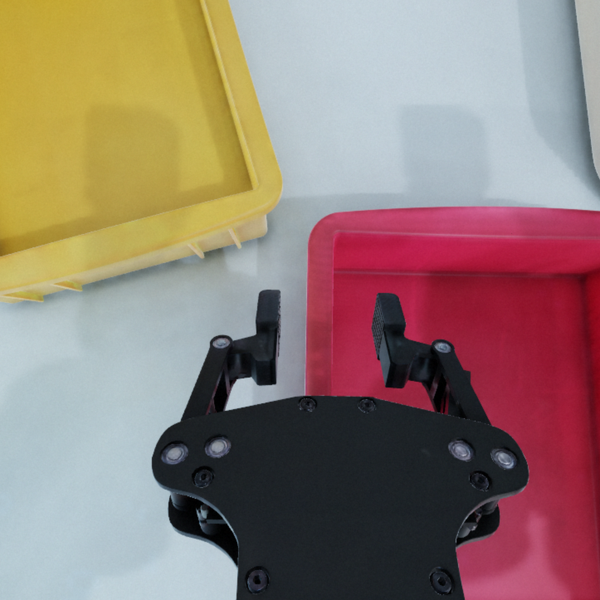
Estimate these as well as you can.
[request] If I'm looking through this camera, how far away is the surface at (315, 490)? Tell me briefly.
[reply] The surface at (315, 490) sits 9.6 cm from the camera.
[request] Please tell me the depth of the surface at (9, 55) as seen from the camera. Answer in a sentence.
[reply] By my estimate, the surface at (9, 55) is 27.4 cm from the camera.
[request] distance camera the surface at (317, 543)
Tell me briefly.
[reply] The scene depth at the surface at (317, 543) is 8.7 cm.
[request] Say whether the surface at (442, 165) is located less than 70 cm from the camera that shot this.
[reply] yes
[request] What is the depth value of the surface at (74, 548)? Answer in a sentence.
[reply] From where the picture was taken, the surface at (74, 548) is about 23.8 cm away.
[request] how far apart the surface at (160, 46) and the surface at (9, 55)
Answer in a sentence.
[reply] The real-world distance between the surface at (160, 46) and the surface at (9, 55) is approximately 9.5 cm.
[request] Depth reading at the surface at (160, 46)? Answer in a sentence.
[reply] From the lens, the surface at (160, 46) is about 27.6 cm away.
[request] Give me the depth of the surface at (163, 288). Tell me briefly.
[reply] The surface at (163, 288) sits 25.9 cm from the camera.
